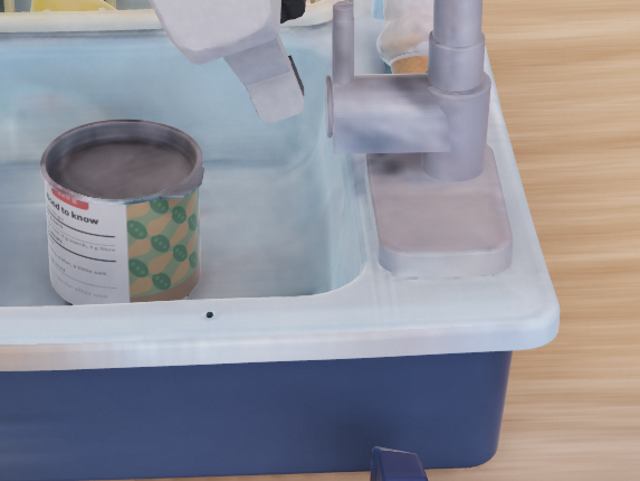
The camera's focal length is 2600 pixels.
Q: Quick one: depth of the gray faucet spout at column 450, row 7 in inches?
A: The depth is 39.0 in.
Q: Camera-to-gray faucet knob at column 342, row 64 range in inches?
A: About 39.7 in.
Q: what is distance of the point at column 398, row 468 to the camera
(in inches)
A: The camera is 37.4 in from the point at column 398, row 468.
